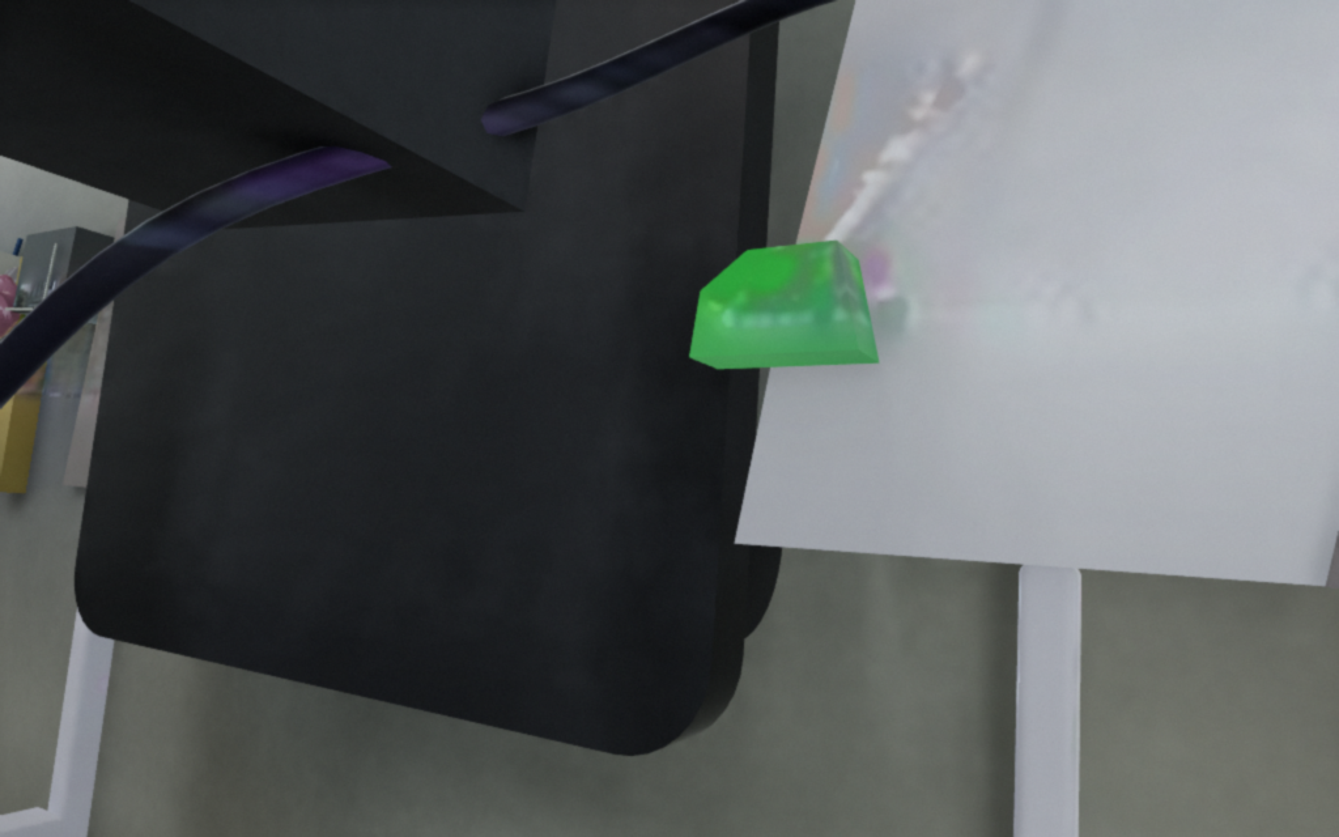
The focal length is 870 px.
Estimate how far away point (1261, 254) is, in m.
0.269
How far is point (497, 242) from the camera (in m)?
0.509
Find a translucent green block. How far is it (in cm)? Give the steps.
Location: (768, 330)
Opposite edges: (697, 308), (866, 301)
Size in the image = sqrt((866 - 697)**2 + (308 - 301)**2) = 169 px
Actual size ~ 6.4 cm
Depth = focal length * actual size / size in the image = 870 * 6.4 / 169 = 32.9 cm
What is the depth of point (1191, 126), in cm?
28.3
